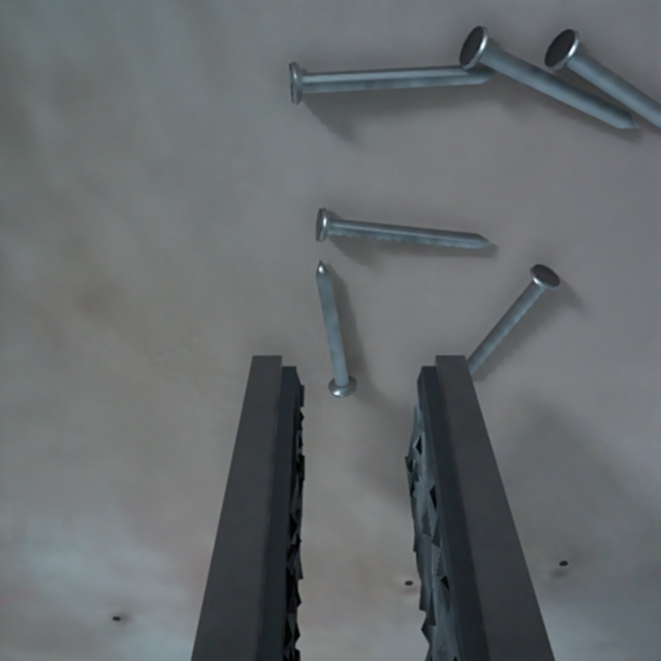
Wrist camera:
In the real scene, the silver nail near 348,387 and the spot at pixel 590,84 are separated by 54 millimeters, point to point.
The direct distance between the spot at pixel 271,227 and the spot at pixel 458,200 works out to 25 millimeters.
The distance from the camera to the spot at pixel 365,232 is 89 millimeters.
The distance from the spot at pixel 365,232 to the spot at pixel 421,241 is 8 millimeters.
Measured from the camera, the silver nail near 348,387 is 107 millimeters away.
The depth of the spot at pixel 44,648 is 173 millimeters.
